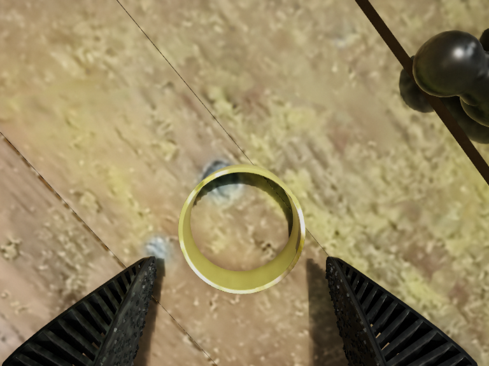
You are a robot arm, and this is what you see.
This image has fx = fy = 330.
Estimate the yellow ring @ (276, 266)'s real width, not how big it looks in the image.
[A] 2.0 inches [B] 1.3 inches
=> A
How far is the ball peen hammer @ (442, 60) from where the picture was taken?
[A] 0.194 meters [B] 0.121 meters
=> B
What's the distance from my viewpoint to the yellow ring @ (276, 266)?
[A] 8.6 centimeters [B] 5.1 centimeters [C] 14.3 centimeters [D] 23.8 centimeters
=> C
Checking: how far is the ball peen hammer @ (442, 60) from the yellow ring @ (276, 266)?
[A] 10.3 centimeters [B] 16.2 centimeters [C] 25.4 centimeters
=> A
